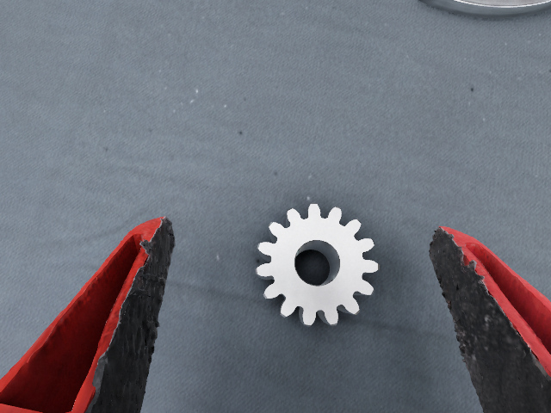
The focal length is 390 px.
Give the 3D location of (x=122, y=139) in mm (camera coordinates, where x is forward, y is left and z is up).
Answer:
(170, 67, 29)

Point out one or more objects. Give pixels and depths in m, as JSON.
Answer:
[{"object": "silver gear", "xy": [338, 249], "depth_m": 0.133}]

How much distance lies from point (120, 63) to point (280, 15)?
78 mm

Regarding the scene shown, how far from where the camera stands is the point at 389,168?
167 mm

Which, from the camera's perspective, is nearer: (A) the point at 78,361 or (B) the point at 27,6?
(A) the point at 78,361

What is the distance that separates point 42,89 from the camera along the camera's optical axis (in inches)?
6.93

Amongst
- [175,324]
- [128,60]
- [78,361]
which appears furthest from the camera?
[128,60]

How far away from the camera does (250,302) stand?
0.154 metres

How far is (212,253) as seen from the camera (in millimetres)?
159

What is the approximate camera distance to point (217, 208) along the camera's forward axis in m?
0.163

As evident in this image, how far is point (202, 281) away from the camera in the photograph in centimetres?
15.6

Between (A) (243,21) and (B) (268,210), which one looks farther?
(A) (243,21)

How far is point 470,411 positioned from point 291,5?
0.621 feet

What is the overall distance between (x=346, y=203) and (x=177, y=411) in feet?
0.342

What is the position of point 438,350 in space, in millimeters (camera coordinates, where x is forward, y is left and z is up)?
(149, -63, -56)

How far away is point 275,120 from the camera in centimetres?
17.2

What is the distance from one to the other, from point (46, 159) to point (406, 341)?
16.8 cm

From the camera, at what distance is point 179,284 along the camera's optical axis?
0.156 meters
